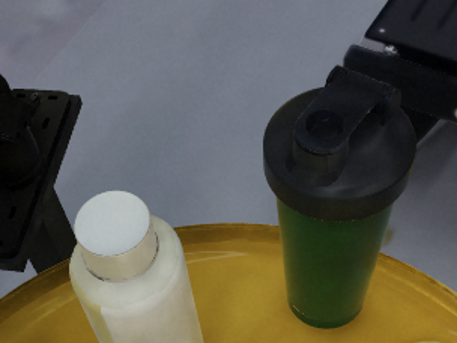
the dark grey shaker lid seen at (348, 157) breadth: 9.3cm.
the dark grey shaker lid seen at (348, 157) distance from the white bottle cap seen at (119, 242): 14.7cm.
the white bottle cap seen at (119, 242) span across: 4.2cm.
